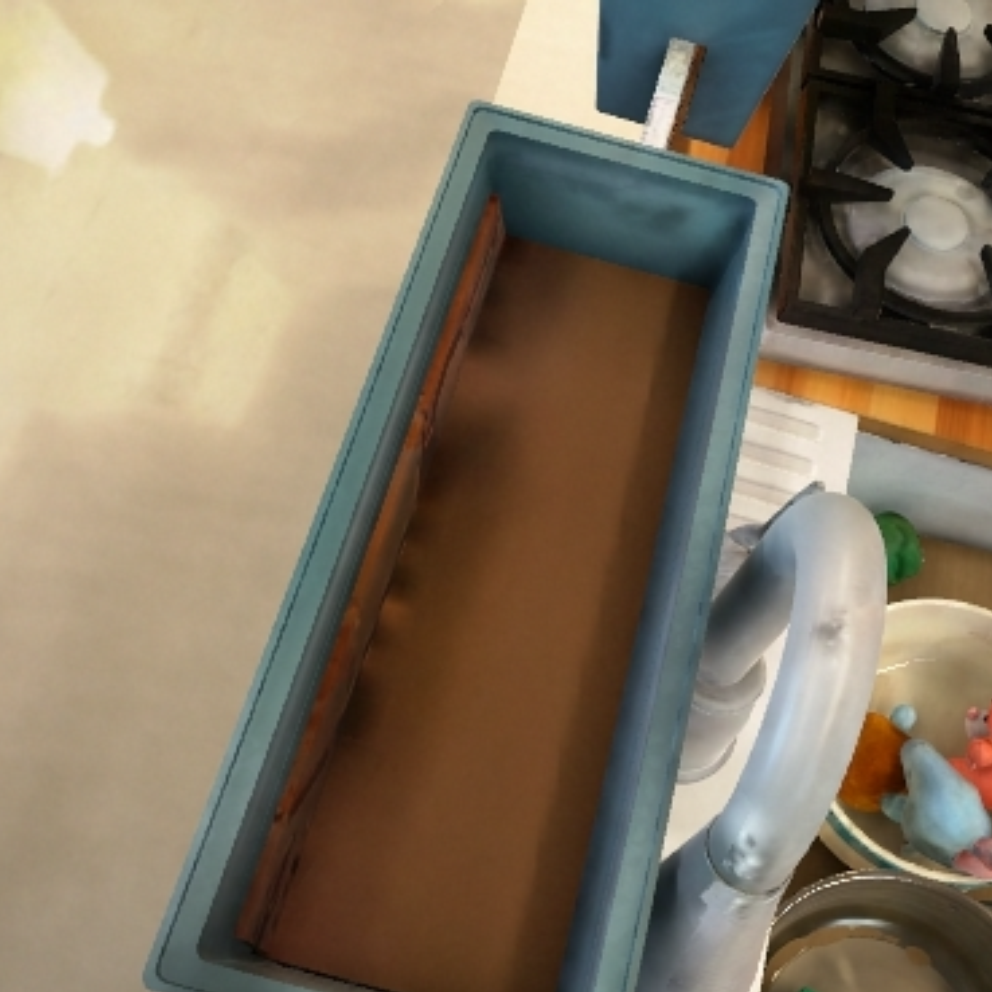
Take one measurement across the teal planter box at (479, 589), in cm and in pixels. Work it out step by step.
Physical span ≈ 10.1 cm
Opposite edges: (304, 543), (701, 648)
Span in pixels = √((701 − 304)² + (648 − 543)²) = 411 px
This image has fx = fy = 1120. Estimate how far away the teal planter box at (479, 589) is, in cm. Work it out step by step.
Distance from the camera = focal length × physical span / span in pixels = 1120 × 10.1 / 411 = 27.5 cm
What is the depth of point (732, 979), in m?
0.26
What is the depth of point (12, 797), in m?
0.95
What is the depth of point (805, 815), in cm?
22.3
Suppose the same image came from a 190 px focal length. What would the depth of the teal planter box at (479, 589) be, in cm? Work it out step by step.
Distance from the camera = focal length × physical span / span in pixels = 190 × 10.1 / 411 = 4.7 cm
